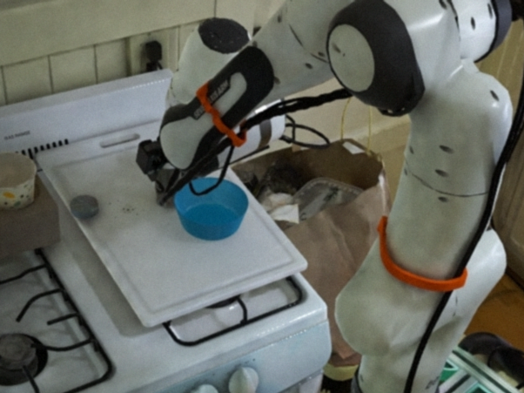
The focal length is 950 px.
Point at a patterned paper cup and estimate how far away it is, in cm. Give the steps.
Pixel: (9, 182)
Endpoints: (5, 151), (5, 210)
Apparent size = 210 - 151 = 59 px
True size: about 9.6 cm
Depth = focal length * true size / apparent size = 950 * 9.6 / 59 = 154.6 cm
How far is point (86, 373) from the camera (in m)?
1.419
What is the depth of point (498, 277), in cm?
121.5
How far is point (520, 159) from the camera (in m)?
2.779
